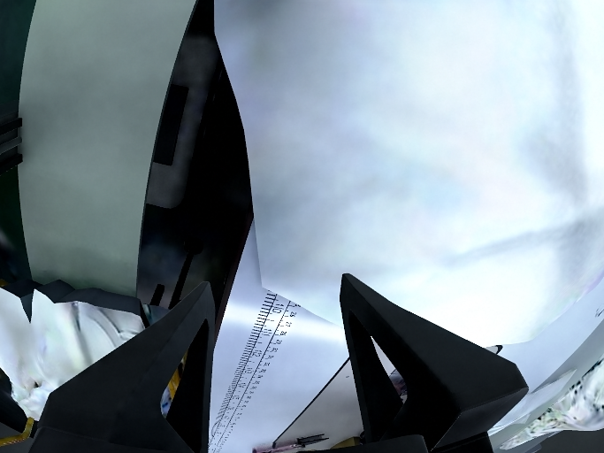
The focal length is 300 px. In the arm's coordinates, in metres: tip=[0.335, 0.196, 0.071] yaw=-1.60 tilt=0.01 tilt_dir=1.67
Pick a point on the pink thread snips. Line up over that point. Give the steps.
Pink thread snips: at (267, 449)
Where the gripper would land: (274, 233)
Offset right in the picture ≈ -0.023 m
Offset up in the picture ≈ -0.313 m
Picture right, in the arm's axes = (cos(yaw), sin(yaw)) = (cos(-1.60), sin(-1.60)) = (-0.029, -1.000)
Picture up, in the arm's axes = (-sin(yaw), cos(yaw)) = (1.000, -0.029)
Move = offset right * picture right + offset up * picture up = -0.023 * (-0.029, -1.000) + (-0.313) * (1.000, -0.029) = (-0.312, 0.032) m
Goal = tip + move = (0.335, 0.196) + (-0.312, 0.032) = (0.023, 0.228) m
Distance to move = sqrt((-0.312)^2 + 0.032^2) = 0.314 m
Lined up before moving (within 0.02 m)? 0.314 >= 0.02, so no
